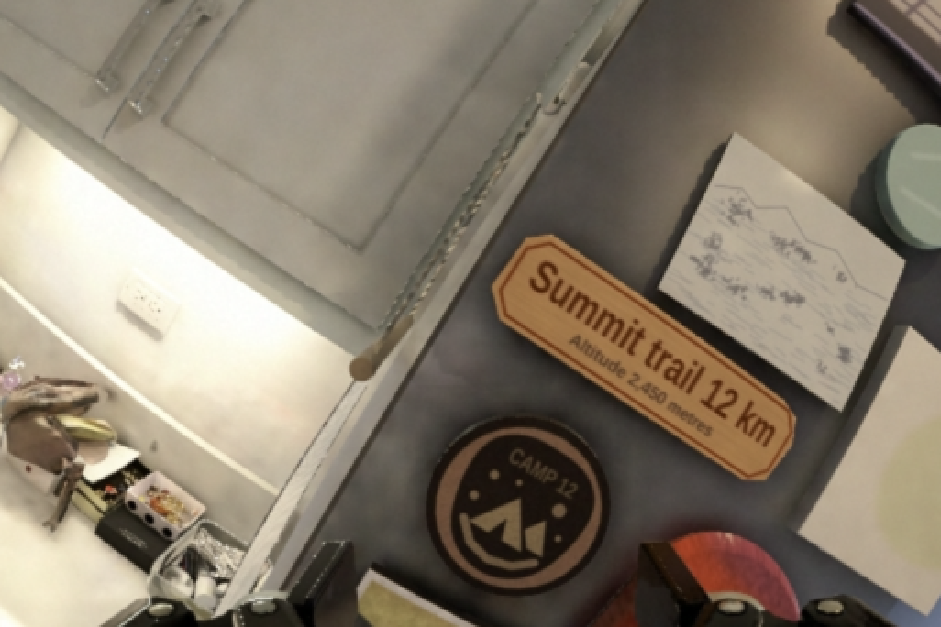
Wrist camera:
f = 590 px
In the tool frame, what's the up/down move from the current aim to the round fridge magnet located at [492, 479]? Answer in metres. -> Nudge it 0.015 meters up.
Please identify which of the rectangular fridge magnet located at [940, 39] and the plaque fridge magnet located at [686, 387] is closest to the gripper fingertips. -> My pick is the plaque fridge magnet.
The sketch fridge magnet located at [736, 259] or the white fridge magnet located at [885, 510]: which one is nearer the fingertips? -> Should be the sketch fridge magnet.
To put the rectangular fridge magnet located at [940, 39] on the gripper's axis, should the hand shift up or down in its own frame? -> In the gripper frame, the vertical direction toward the rectangular fridge magnet located at [940, 39] is up.
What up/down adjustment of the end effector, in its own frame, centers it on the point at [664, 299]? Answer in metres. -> The TCP, moving up or down in the gripper frame to center on the point at [664, 299], needs to go 0.071 meters up.
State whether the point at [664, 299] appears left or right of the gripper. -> Hmm, right.
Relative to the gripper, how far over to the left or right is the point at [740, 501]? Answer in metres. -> Roughly 0.086 meters to the right for the point at [740, 501].
